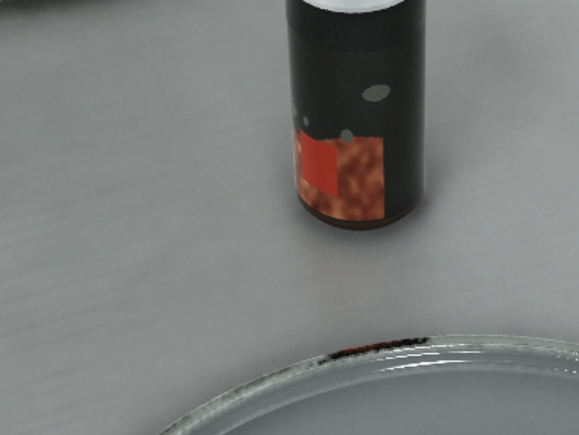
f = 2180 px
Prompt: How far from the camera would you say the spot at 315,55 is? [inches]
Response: 24.6 in

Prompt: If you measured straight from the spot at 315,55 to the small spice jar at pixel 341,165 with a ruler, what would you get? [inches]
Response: 1.6 in

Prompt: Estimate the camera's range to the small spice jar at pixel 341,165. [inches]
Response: 25.6 in

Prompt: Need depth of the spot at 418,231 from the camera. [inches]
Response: 26.4 in

